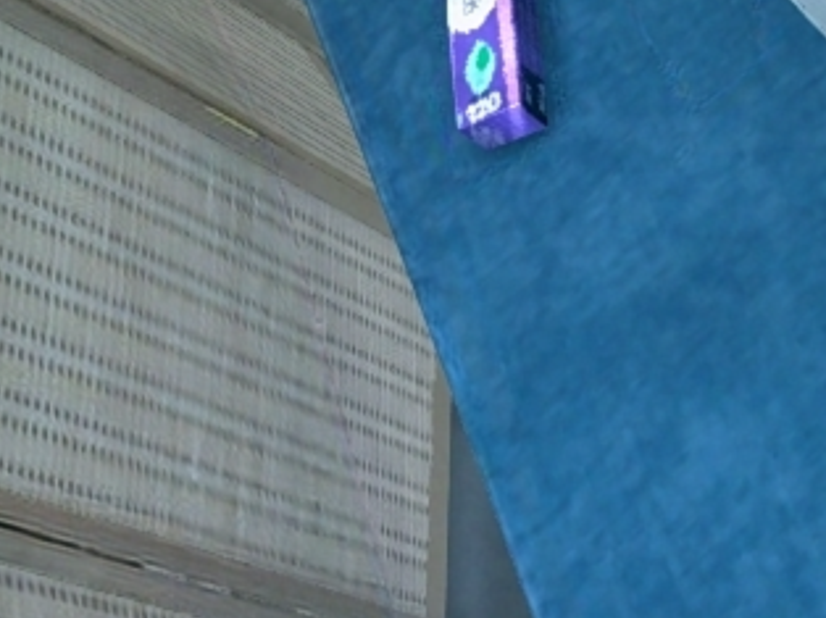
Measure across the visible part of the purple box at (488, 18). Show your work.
True size ≈ 6.2 cm
Endpoints: (447, 22), (536, 14)
Apparent size = √((536 - 447)² + (22 - 14)²) = 89 px
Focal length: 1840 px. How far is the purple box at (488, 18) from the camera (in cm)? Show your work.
Depth = focal length × true size / apparent size = 1840 × 6.2 / 89 = 128.2 cm
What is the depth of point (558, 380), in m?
1.185
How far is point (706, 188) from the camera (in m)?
1.173
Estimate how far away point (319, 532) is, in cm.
191.0
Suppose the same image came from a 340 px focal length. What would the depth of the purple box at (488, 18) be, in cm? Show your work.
Depth = focal length × true size / apparent size = 340 × 6.2 / 89 = 23.7 cm
